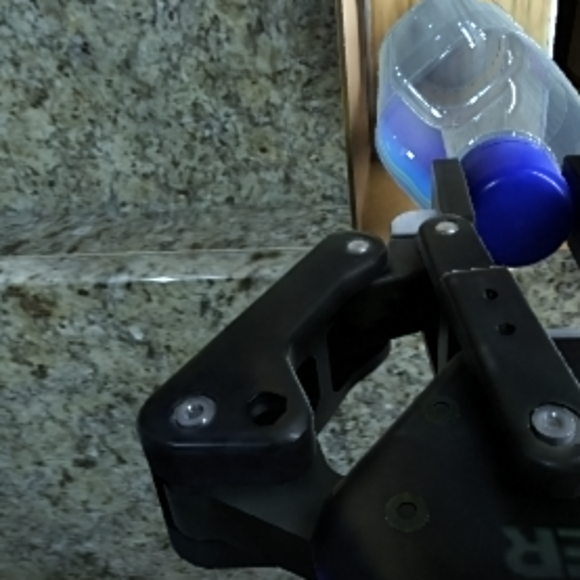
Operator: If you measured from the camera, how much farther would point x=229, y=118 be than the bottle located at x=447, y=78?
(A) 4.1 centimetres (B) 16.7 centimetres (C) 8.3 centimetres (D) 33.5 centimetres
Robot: D
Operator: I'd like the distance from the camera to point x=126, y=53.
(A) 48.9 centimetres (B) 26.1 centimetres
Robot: A
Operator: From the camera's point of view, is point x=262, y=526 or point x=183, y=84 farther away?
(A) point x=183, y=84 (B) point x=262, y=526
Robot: A
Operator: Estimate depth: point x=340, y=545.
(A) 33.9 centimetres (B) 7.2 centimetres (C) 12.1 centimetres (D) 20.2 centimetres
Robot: B
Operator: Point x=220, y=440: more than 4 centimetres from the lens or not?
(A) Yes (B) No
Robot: A
